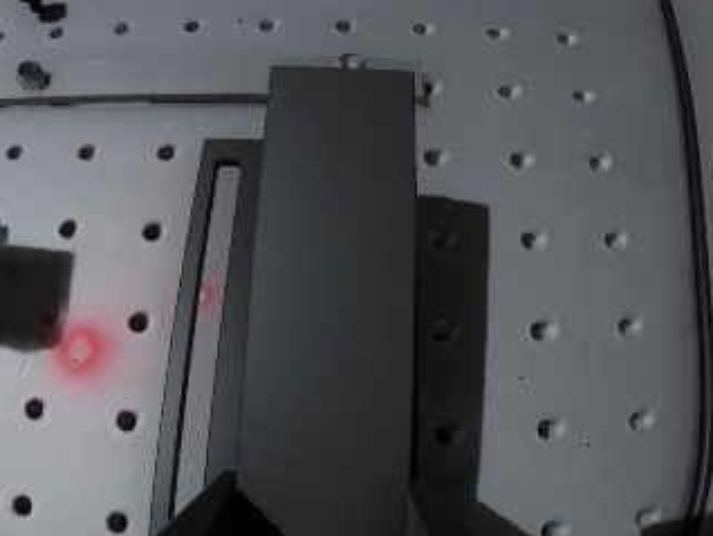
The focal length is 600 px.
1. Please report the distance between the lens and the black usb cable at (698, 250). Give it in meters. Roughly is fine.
approximately 0.15m
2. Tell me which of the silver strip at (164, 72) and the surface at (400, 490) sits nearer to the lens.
the surface at (400, 490)
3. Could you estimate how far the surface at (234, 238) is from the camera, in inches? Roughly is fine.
approximately 5in
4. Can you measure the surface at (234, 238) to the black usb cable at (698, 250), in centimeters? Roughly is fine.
approximately 12cm
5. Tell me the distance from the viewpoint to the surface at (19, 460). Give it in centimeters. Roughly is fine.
approximately 13cm
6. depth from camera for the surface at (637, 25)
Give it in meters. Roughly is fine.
approximately 0.19m
